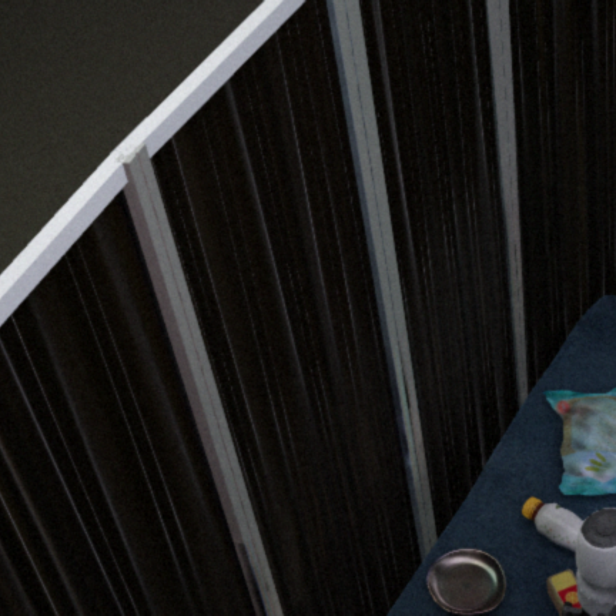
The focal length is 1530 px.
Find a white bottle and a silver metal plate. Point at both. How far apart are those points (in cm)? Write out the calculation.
White bottle: at (558, 524), depth ~ 265.1 cm
Silver metal plate: at (485, 589), depth ~ 264.7 cm
Offset across the image ~ 17.0 cm
Depth offset = 265.1 - 264.7 = 0.4 cm
Distance = sqrt(offset across the image**2 + depth offset**2) = sqrt(17.0**2 + 0.4**2) = 17.0 cm
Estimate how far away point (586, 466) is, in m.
2.757
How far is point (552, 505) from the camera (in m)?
2.680
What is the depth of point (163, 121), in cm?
195.8
